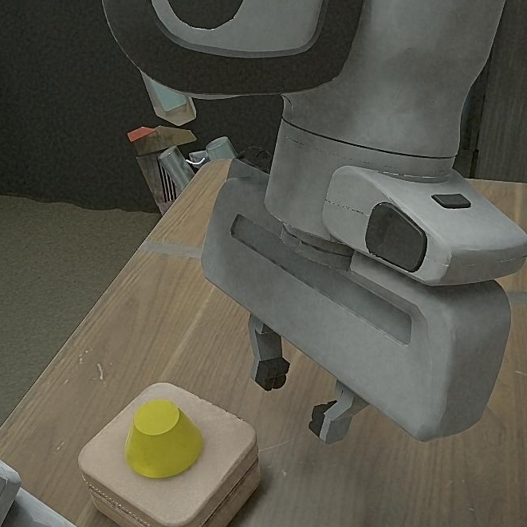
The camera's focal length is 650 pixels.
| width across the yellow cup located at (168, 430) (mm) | 50 |
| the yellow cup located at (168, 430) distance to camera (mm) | 413 |
